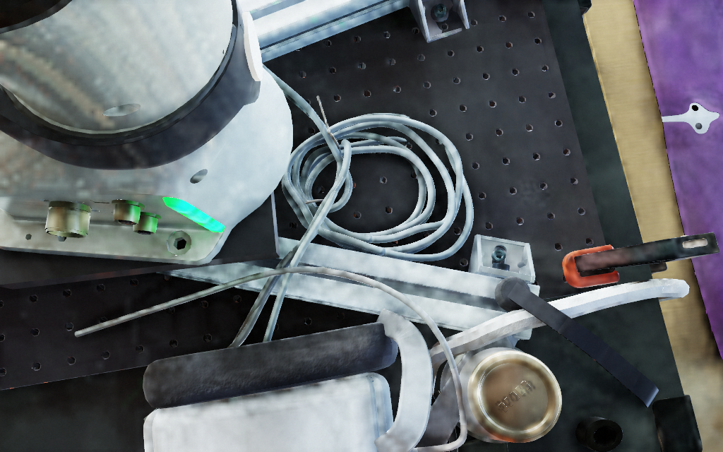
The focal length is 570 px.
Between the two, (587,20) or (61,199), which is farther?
(587,20)

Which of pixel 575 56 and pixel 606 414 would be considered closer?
pixel 606 414

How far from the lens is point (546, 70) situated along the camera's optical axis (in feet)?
1.598

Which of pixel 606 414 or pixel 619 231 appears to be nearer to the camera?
pixel 606 414

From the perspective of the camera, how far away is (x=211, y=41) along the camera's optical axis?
0.806 ft

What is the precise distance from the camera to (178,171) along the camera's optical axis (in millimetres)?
301

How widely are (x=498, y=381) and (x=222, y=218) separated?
206 millimetres

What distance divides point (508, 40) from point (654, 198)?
0.727 feet

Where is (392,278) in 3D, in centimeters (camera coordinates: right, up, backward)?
(2.2, -3.8, -40.9)

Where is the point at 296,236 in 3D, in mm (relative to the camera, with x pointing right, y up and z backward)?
(-51, -8, -449)

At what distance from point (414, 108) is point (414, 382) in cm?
22.8

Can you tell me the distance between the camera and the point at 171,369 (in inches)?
14.43

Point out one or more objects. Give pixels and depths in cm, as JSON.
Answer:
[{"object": "dark flat strip", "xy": [518, 292], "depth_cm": 38.8}, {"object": "metal cup", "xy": [507, 382], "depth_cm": 36.8}, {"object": "grey cable", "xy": [415, 225], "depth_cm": 43.8}, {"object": "curved white strip", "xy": [579, 301], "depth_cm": 39.6}, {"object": "black hollow cylinder", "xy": [610, 426], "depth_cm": 41.5}]

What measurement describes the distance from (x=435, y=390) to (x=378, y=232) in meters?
0.128

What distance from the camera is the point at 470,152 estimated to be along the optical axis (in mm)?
466

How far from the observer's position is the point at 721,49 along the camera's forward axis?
1.948ft

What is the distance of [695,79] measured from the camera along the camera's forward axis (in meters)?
0.585

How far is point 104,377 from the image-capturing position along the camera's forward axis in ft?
1.426
